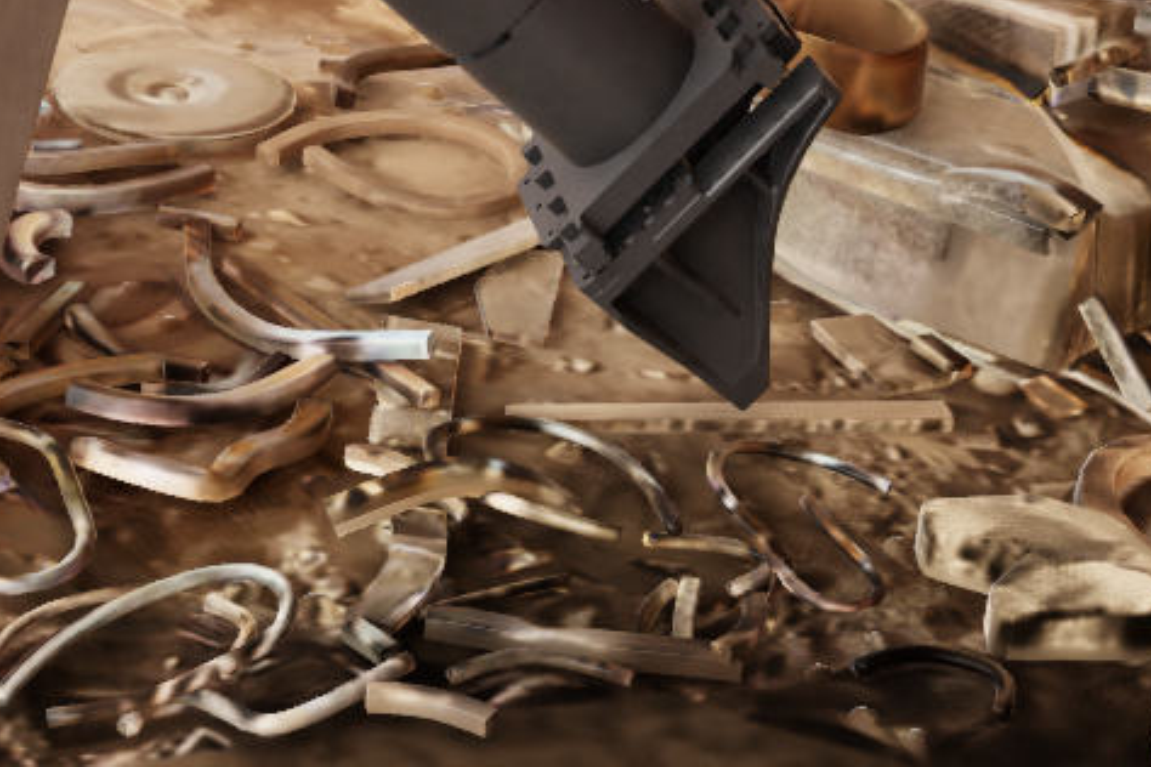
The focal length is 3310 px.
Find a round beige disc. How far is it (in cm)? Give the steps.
Pixel: (188, 76)
Edges: (53, 90), (293, 104)
Apparent span = sqrt((293 - 53)^2 + (104 - 90)^2) = 240 px
Real span: about 9.4 cm
Depth = focal length * real span / apparent span = 3310 * 9.4 / 240 = 129.6 cm
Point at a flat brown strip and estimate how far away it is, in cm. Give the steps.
Pixel: (882, 418)
Edges: (546, 418), (953, 415)
Apparent span = sqrt((953 - 546)^2 + (418 - 415)^2) = 407 px
Real span: about 13.8 cm
Depth = focal length * real span / apparent span = 3310 * 13.8 / 407 = 112.2 cm
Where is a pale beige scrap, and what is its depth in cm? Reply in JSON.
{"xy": [999, 547], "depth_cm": 99.9}
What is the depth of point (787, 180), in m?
1.024
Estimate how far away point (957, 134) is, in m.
1.163
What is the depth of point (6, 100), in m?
0.700
